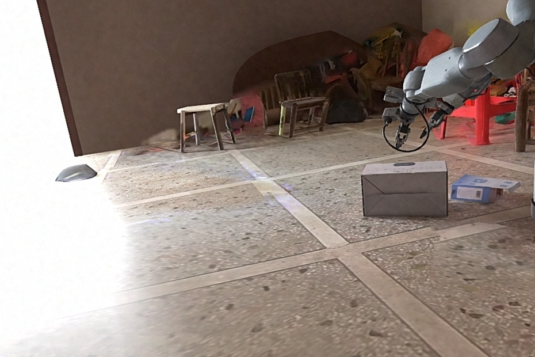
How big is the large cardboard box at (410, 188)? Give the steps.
True size ≈ 28.0 cm
Edges: (361, 188), (447, 188)
Apparent size = 447 - 361 = 86 px
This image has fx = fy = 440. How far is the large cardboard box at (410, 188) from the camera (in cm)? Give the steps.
Distance from the camera = focal length · true size / apparent size = 440 · 28.0 / 86 = 143.3 cm
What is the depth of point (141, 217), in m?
1.98
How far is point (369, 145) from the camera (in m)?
2.83
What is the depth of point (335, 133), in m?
3.45
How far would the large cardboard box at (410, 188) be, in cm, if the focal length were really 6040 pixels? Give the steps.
Distance from the camera = focal length · true size / apparent size = 6040 · 28.0 / 86 = 1966.5 cm
